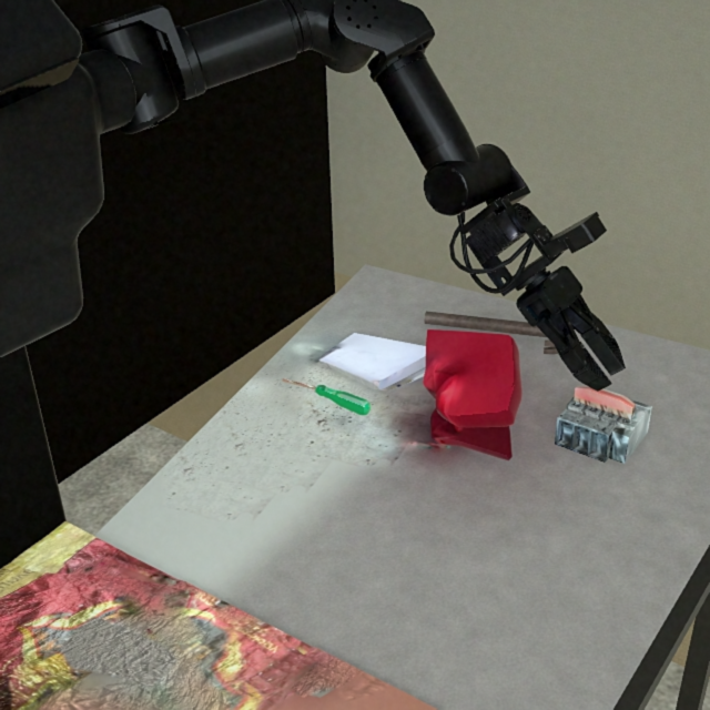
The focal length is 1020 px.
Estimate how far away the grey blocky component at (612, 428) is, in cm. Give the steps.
Actual span ~ 11.9 cm
Endpoints: (564, 410), (642, 439)
Apparent span = sqrt((642 - 564)**2 + (439 - 410)**2) = 83 px
Distance = focal length * actual span / apparent span = 1020 * 11.9 / 83 = 146.2 cm
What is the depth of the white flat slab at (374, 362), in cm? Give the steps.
Actual span ~ 15.7 cm
Endpoints: (325, 353), (416, 370)
Apparent span = sqrt((416 - 325)**2 + (370 - 353)**2) = 93 px
Distance = focal length * actual span / apparent span = 1020 * 15.7 / 93 = 172.2 cm
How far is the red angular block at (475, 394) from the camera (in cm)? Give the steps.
Actual span ~ 14.6 cm
Endpoints: (427, 391), (521, 398)
Apparent span = sqrt((521 - 427)**2 + (398 - 391)**2) = 94 px
Distance = focal length * actual span / apparent span = 1020 * 14.6 / 94 = 158.4 cm
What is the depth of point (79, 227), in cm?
130.0
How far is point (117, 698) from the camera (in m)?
1.061
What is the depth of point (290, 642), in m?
1.162
